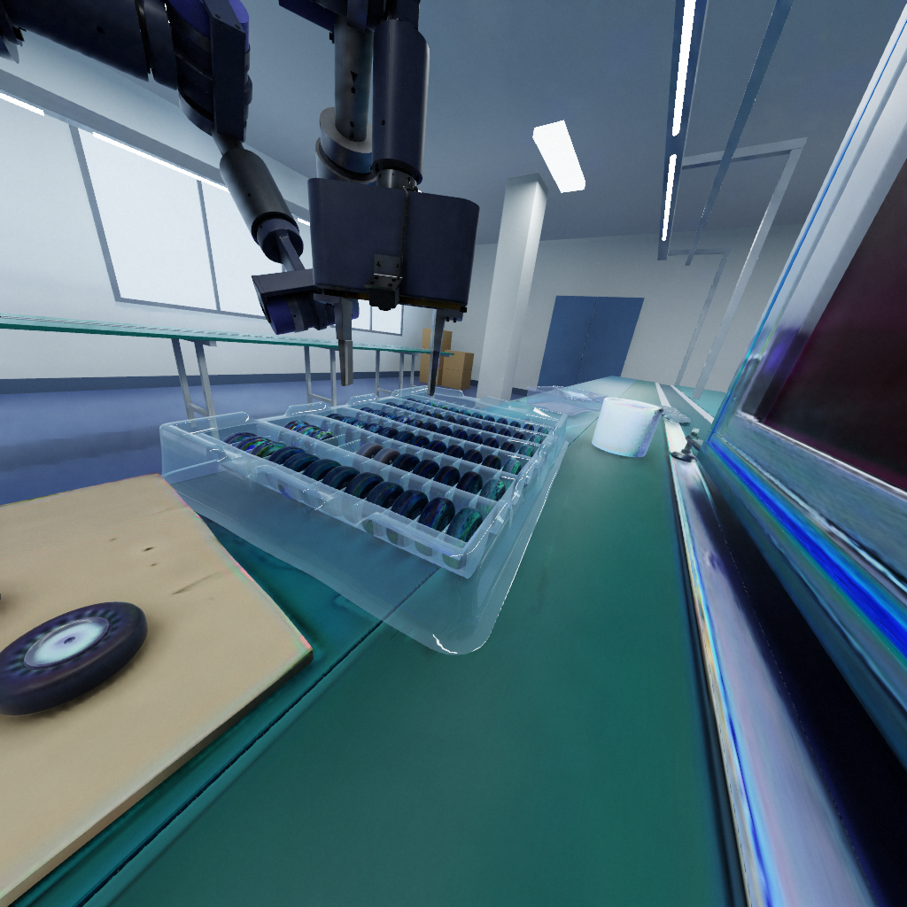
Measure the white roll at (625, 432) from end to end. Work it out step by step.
Actual span ≈ 11.0 cm
Edge pixels: (619, 455), (634, 400)
Span in the image = √((634 - 619)² + (455 - 400)²) = 57 px
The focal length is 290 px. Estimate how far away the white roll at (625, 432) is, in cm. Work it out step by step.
Distance from the camera = focal length × actual span / span in the image = 290 × 11.0 / 57 = 56.0 cm
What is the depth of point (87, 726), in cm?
11.0
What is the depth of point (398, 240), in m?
0.272
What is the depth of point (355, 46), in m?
0.250
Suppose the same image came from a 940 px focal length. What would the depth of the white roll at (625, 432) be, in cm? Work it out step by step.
Distance from the camera = focal length × actual span / span in the image = 940 × 11.0 / 57 = 181.4 cm
